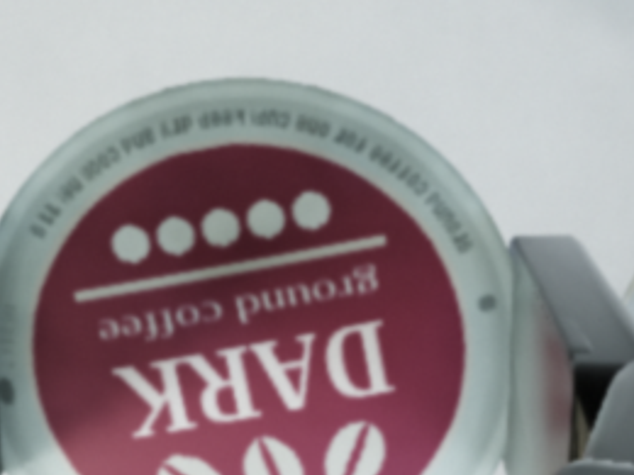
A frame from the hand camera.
camera range to the spot at x=615, y=23 (cm): 21.7
the spot at x=259, y=376 → the spot at x=615, y=23 length (cm): 12.3
depth at the spot at x=476, y=205 (cm): 11.5
d(the spot at x=242, y=198, the spot at x=52, y=96) (cm): 11.4
depth at the spot at x=259, y=376 (cm): 11.8
farther item, the spot at x=52, y=96 vs the spot at x=181, y=432: spot at x=52, y=96
range to the spot at x=181, y=354 (cm): 11.8
the spot at x=242, y=198 depth from viewpoint (cm): 11.5
